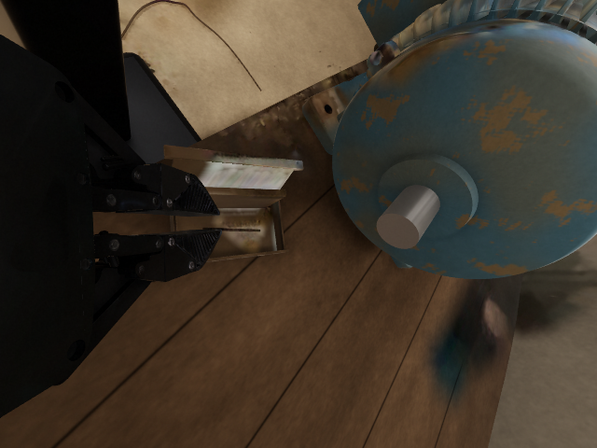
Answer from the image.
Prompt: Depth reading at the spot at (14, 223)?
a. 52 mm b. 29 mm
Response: a

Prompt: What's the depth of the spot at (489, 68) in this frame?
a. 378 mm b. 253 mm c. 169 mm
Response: c

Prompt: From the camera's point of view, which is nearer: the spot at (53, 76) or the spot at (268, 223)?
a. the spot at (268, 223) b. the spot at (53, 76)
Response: b

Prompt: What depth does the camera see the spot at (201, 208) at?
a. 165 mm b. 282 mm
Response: a

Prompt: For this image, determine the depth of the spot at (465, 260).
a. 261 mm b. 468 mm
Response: a

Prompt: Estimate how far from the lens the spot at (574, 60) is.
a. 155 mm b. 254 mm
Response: a

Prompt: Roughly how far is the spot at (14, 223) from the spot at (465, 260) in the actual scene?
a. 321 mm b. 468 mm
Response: a

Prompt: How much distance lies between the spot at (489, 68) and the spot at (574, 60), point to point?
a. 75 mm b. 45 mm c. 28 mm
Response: b

